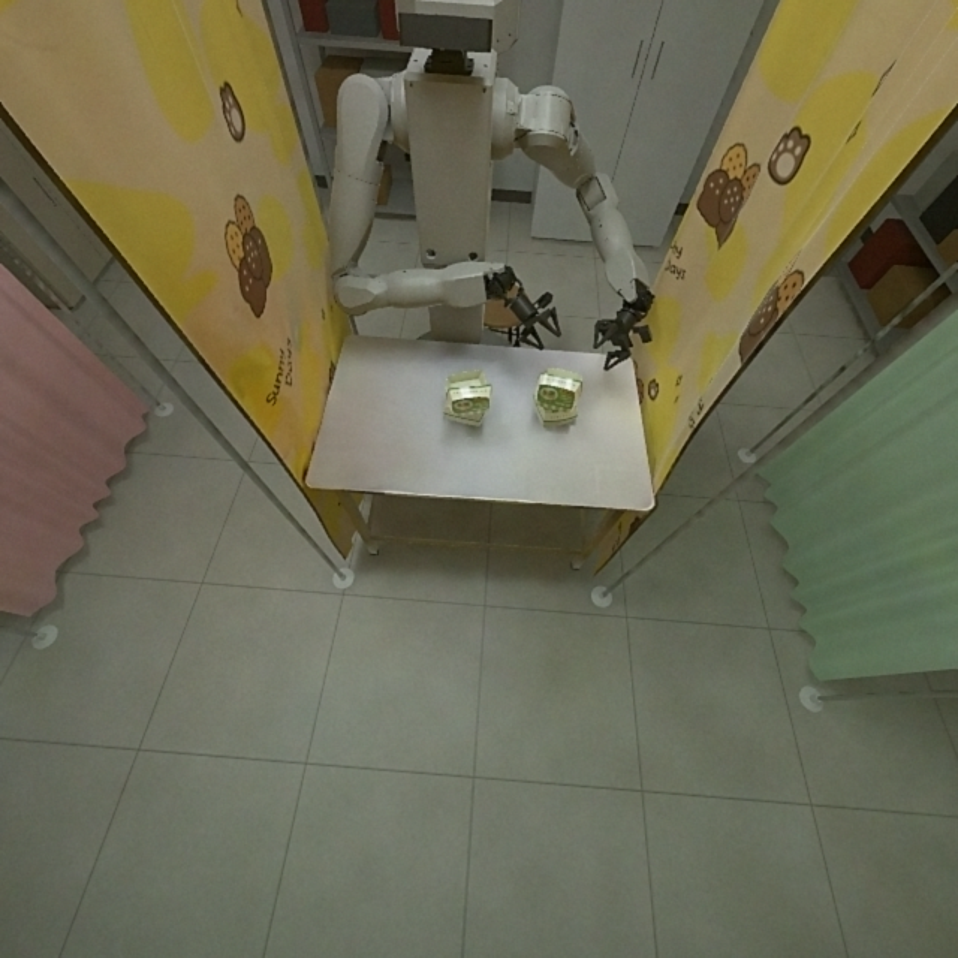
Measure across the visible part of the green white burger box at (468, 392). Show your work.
Actual span ≈ 12.4 cm
Edges: (446, 395), (492, 390)
Span in the image = √((492 − 446)² + (395 − 390)²) = 46 px
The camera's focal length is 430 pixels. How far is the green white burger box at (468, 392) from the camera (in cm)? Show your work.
Depth = focal length × actual span / span in the image = 430 × 12.4 / 46 = 115.9 cm
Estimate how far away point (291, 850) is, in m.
1.422
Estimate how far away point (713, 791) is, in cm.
153.9
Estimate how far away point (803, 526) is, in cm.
182.0
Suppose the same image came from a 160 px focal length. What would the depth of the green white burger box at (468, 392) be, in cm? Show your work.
Depth = focal length × actual span / span in the image = 160 × 12.4 / 46 = 43.1 cm
